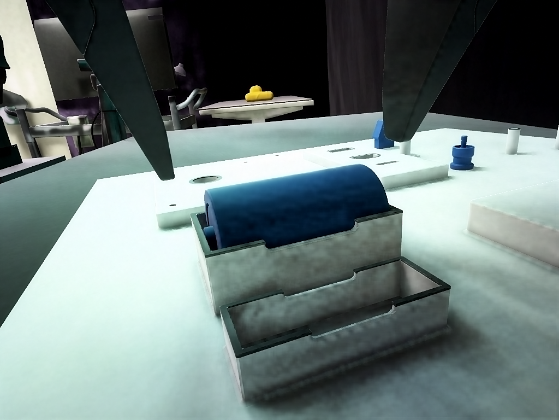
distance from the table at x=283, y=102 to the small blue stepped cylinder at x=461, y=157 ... 1572 mm.
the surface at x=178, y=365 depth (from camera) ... 83 mm.
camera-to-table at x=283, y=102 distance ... 1710 mm.
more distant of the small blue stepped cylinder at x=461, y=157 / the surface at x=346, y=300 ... The small blue stepped cylinder at x=461, y=157.
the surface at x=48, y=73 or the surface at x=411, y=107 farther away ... The surface at x=48, y=73.
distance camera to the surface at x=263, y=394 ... 73 mm.
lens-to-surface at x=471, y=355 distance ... 79 mm.
